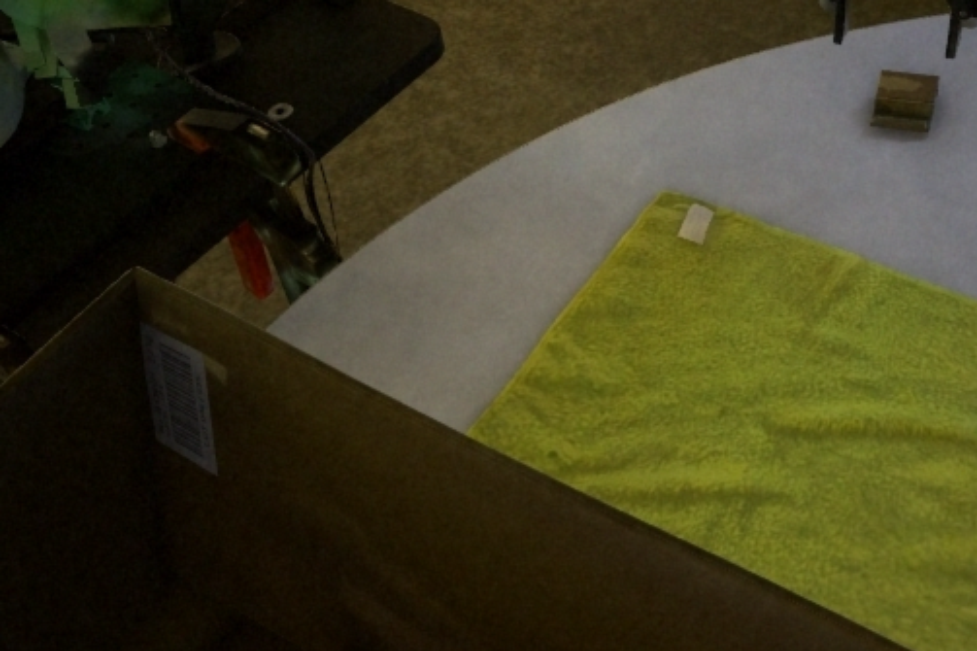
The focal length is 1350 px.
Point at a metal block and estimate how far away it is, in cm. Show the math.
Location: (917, 92)
Endpoints: (876, 98), (935, 104)
Size in pixels = sqrt((935 - 876)^2 + (104 - 98)^2) = 59 px
Actual size: about 4.3 cm
Distance from the camera = focal length * actual size / size in pixels = 1350 * 4.3 / 59 = 98.4 cm
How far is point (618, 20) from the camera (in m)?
2.283
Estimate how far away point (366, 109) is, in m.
1.019
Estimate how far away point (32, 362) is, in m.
0.586
